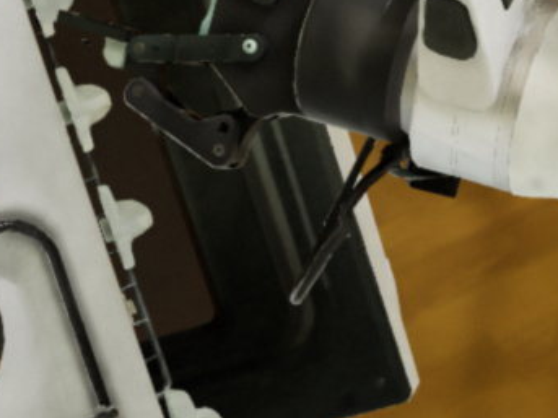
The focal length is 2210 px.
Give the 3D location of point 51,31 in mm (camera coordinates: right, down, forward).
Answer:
(-130, -101, 1260)

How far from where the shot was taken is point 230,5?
3.262 ft

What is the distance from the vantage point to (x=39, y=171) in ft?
3.93

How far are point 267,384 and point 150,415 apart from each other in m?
0.42

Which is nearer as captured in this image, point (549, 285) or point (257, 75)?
point (257, 75)

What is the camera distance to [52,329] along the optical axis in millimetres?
1212

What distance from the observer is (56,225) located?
120.1cm

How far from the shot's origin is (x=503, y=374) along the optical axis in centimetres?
248.7

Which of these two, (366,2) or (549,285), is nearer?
(366,2)

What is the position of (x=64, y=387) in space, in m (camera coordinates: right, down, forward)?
(-0.119, 0.099, 1.218)

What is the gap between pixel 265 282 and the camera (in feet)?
5.26

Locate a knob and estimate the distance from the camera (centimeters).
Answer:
(124, 225), 125.6 centimeters

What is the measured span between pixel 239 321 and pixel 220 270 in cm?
4.0

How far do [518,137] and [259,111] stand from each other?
0.13m

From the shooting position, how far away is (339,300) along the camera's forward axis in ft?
5.30

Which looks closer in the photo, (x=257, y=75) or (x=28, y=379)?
(x=257, y=75)

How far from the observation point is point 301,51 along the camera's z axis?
3.143ft
